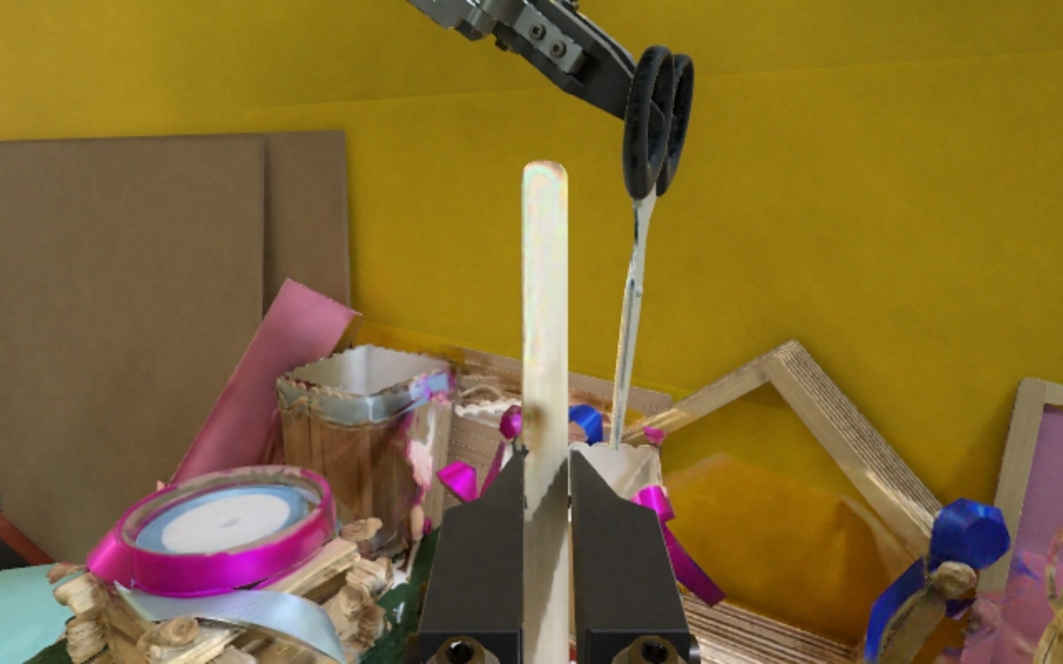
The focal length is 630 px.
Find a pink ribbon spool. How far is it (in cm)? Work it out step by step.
Location: (223, 566)
Endpoints: (86, 557), (335, 507)
Span in the image = √((335 - 86)² + (557 - 507)²) = 254 px
Real span ≈ 12.5 cm
Depth = focal length · real span / span in the image = 630 · 12.5 / 254 = 31.0 cm
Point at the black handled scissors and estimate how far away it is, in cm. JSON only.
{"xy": [643, 150], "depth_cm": 21.0}
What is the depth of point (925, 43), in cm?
26.9
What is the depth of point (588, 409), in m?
0.34
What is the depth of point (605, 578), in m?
0.08
